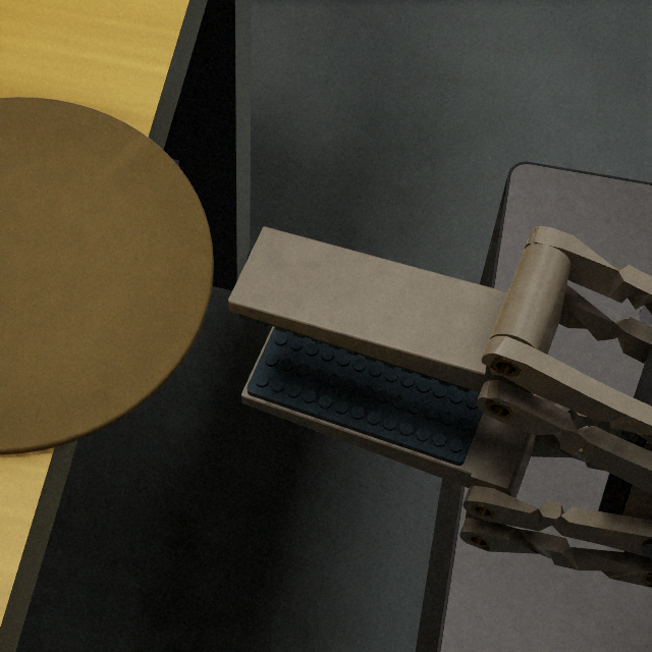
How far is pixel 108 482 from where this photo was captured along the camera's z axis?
3.897ft

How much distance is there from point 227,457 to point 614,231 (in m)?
0.372

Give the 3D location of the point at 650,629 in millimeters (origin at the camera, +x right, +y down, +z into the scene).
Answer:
(166, 155, 847)

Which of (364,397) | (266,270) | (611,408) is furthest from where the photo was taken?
(364,397)

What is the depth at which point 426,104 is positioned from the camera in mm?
1354

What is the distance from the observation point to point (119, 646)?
3.715ft

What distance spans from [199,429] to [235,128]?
248 millimetres

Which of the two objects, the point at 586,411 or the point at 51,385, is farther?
the point at 51,385

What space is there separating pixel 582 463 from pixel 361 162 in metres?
0.494

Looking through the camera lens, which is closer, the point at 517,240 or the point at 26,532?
the point at 26,532

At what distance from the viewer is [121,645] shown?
44.60 inches

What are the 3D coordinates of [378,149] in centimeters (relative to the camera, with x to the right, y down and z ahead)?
(4.2, -14.2, 133.2)

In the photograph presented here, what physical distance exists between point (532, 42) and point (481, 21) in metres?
0.046

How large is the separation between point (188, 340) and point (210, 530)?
79.0 centimetres

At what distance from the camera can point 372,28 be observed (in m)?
1.388

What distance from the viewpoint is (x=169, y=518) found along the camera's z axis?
1.177 m

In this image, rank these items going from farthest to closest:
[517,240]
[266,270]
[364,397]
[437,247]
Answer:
[437,247], [517,240], [364,397], [266,270]

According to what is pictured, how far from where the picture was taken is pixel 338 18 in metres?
1.391

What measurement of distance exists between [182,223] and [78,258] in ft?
0.089

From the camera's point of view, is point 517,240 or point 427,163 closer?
point 517,240

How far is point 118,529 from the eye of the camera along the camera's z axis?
117.2 cm

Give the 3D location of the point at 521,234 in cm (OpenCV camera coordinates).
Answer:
(11.2, -5.2, 95.4)

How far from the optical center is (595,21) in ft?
4.599
